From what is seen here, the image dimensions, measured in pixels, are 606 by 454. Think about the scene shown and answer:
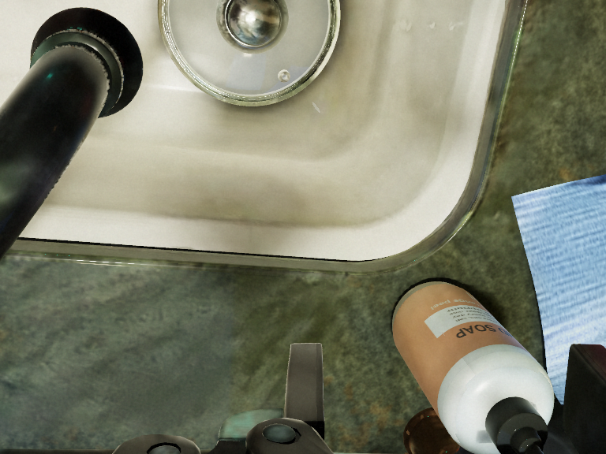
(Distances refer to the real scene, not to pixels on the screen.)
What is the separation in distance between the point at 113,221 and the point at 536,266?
0.295 m

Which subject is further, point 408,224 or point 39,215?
point 408,224

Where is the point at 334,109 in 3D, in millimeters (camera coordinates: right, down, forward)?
(29, -108, 661)

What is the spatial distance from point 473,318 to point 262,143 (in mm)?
282

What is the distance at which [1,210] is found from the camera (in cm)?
17.3

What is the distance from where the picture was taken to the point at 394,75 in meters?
0.600

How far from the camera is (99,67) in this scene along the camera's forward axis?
0.201m

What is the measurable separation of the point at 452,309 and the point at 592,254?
0.431ft

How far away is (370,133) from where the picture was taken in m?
0.631

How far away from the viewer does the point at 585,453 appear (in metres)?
0.152

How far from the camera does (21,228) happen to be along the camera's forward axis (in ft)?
0.595

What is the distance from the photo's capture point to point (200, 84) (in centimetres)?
62.8

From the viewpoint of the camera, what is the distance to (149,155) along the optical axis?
576mm

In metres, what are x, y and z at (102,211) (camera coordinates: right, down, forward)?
(-0.136, -0.010, 0.488)

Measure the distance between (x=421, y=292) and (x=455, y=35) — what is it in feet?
0.616

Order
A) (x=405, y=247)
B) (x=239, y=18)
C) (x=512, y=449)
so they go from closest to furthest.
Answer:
(x=512, y=449) < (x=405, y=247) < (x=239, y=18)

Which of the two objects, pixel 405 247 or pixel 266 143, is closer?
pixel 405 247

